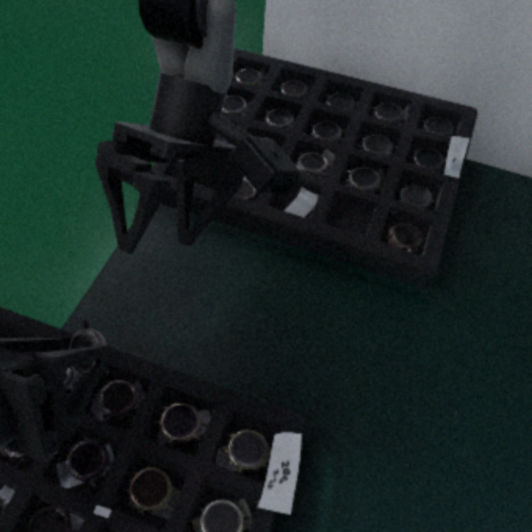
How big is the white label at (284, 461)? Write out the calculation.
Real size ≈ 7.4 cm
Edges: (274, 511), (290, 432)
Apparent size = √((290 - 274)² + (511 - 432)²) = 81 px
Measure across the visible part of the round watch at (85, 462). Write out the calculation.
Real size ≈ 4.0 cm
Edges: (78, 480), (96, 440)
Apparent size = √((96 - 78)² + (480 - 440)²) = 44 px
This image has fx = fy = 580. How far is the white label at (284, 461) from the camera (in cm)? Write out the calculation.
Depth = focal length · real size / apparent size = 580 · 7.4 / 81 = 53.0 cm
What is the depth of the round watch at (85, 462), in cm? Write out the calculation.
Depth = focal length · real size / apparent size = 580 · 4.0 / 44 = 52.7 cm
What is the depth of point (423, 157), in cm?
77.4
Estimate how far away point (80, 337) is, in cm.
49.4
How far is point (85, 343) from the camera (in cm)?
49.1
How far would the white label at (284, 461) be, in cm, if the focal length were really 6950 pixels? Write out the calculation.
Depth = focal length · real size / apparent size = 6950 · 7.4 / 81 = 634.9 cm
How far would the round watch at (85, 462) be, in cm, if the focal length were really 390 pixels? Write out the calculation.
Depth = focal length · real size / apparent size = 390 · 4.0 / 44 = 35.5 cm
